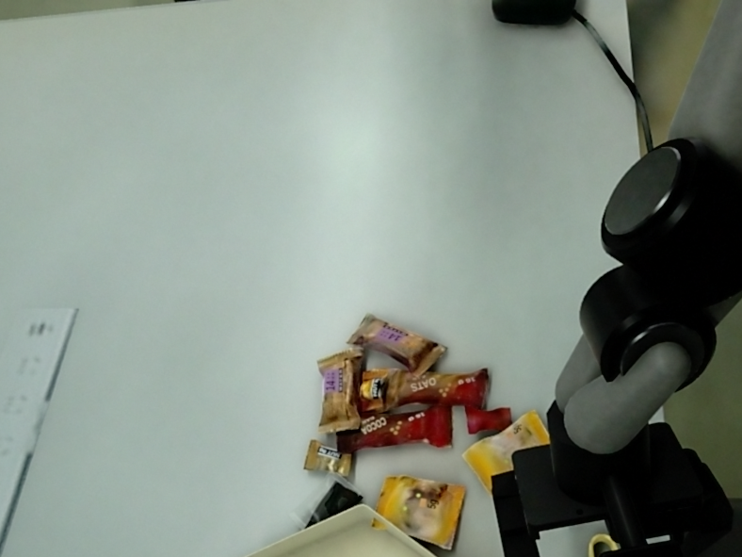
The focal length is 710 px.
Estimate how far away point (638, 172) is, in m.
0.339
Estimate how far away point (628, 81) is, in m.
0.750
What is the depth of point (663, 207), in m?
0.313
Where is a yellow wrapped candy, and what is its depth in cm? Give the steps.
Position in the image: (433, 517)
Opposite edges: (379, 499), (457, 518)
Apparent size = sqrt((457 - 379)**2 + (518 - 499)**2) = 80 px
Real size ~ 6.6 cm
Depth = focal length * real size / apparent size = 710 * 6.6 / 80 = 58.6 cm
